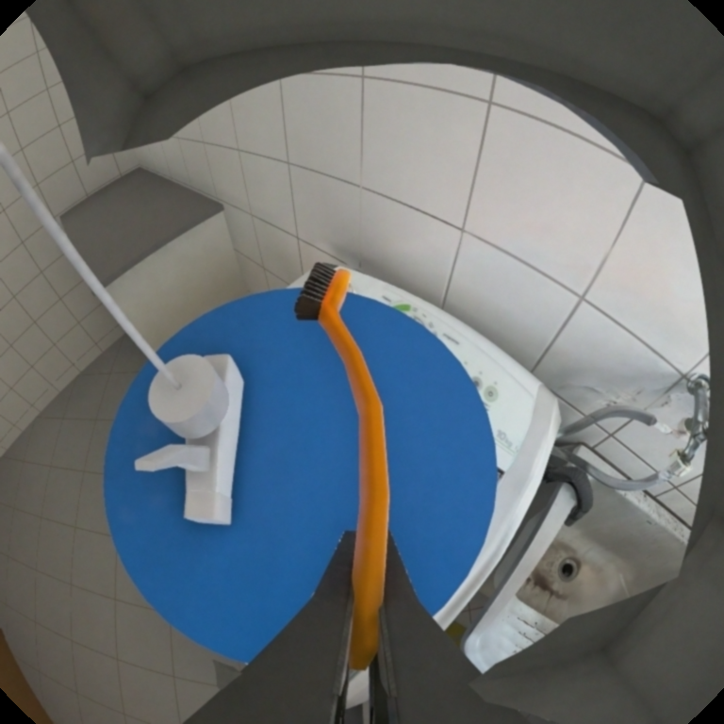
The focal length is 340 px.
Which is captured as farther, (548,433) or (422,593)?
(548,433)

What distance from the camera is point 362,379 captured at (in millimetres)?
104

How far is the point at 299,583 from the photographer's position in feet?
0.387

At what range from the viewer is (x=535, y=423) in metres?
0.424

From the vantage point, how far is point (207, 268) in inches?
41.55

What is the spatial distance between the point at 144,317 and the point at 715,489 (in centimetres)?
120.0

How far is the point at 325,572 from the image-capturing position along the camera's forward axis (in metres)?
0.068

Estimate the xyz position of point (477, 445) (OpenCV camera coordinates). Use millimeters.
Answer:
(56, 40, 152)

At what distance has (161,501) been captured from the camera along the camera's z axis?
0.439 ft

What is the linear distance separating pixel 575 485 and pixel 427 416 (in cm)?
51.6

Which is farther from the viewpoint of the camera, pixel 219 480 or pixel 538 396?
pixel 538 396

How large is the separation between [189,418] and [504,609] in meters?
0.633

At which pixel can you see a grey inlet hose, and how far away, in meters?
[597,473], 0.412 meters

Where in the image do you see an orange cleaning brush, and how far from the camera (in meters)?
[368,575], 0.060 meters

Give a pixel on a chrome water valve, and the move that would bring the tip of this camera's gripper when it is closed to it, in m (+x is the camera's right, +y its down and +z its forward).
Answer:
[699,421], offset (0.425, 0.020, 0.171)

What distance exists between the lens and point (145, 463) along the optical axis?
0.288ft

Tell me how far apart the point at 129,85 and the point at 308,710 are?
0.217ft

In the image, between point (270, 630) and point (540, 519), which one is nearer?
point (270, 630)

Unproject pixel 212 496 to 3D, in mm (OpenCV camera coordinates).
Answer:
(-62, 56, 123)

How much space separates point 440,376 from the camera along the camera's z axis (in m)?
0.173
